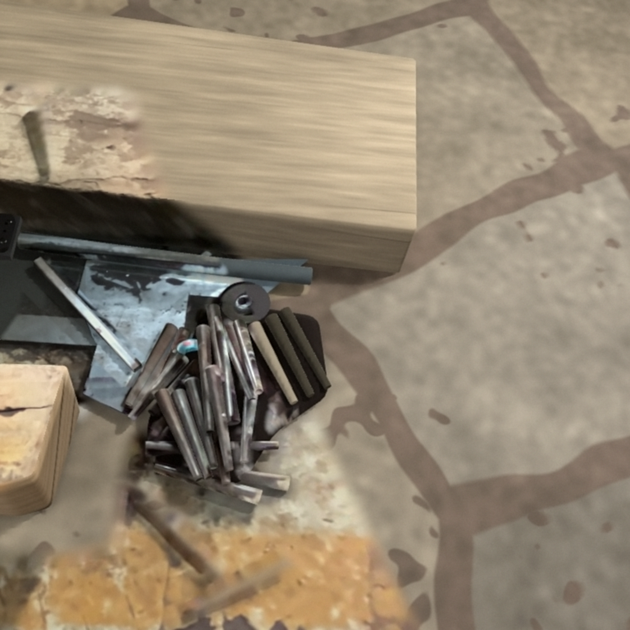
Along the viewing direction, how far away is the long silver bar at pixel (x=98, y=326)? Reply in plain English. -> The camera is 128 cm from the long silver bar at pixel (x=98, y=326).
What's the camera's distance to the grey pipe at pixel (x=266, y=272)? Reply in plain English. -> Roughly 136 cm from the viewpoint.
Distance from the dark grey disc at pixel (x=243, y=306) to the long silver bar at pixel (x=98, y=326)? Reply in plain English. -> roughly 25 cm
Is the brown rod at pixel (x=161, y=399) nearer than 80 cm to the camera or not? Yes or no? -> No
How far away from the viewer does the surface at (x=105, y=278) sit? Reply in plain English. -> Looks like 134 cm.
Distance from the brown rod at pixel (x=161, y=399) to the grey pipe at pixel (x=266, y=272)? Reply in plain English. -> I get 31 cm.
